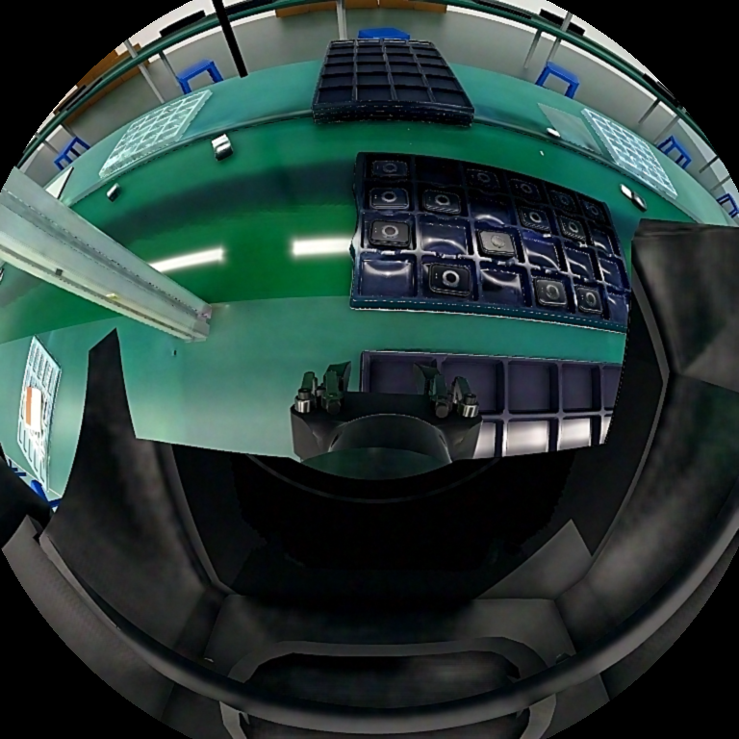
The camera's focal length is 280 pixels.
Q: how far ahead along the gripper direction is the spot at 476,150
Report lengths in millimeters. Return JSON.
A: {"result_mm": 227}
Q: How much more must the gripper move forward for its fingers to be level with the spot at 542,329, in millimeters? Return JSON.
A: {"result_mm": 88}
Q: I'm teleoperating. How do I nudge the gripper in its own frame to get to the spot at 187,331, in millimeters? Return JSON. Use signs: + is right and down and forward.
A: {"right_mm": -229, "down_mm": -27, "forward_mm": 47}
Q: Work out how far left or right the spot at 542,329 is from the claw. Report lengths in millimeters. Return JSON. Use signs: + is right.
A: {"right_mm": 209}
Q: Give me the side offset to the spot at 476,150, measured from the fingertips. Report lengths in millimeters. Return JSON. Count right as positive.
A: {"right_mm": 167}
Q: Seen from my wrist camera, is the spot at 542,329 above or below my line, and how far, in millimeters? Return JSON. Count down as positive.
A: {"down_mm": -24}
